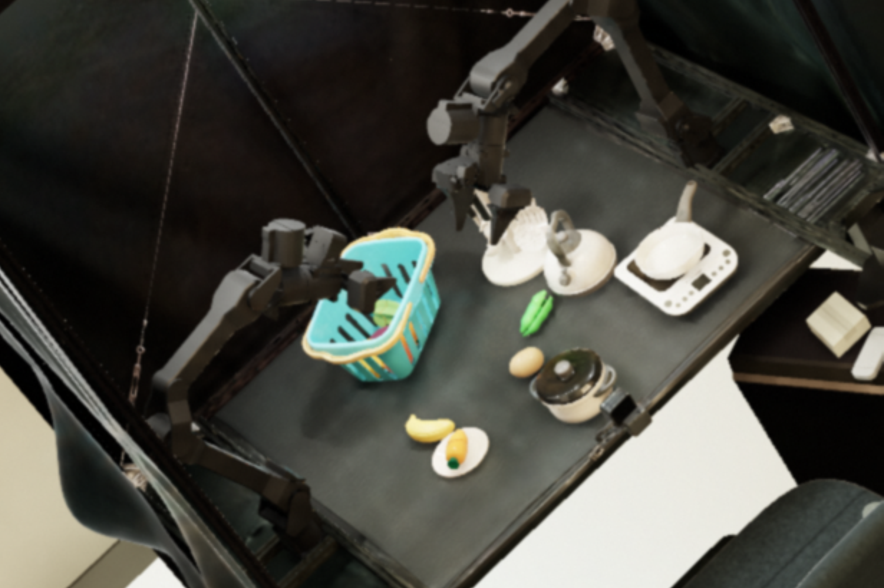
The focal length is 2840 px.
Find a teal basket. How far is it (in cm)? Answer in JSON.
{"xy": [412, 307], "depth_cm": 468.5}
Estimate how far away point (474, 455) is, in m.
4.527
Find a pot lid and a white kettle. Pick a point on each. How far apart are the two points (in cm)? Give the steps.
Pot lid: pixel (561, 386), depth ≈ 443.7 cm
White kettle: pixel (599, 261), depth ≈ 464.6 cm
Difference in the image plane ≈ 21.0 cm
Depth difference = 464.6 − 443.7 = 20.9 cm
Straight-line distance = √(difference in the image plane² + depth difference²) = √(21.0² + 20.9²) = 29.6 cm
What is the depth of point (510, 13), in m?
4.986
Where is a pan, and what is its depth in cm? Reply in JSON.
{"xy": [682, 253], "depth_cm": 456.1}
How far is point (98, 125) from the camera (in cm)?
462.9
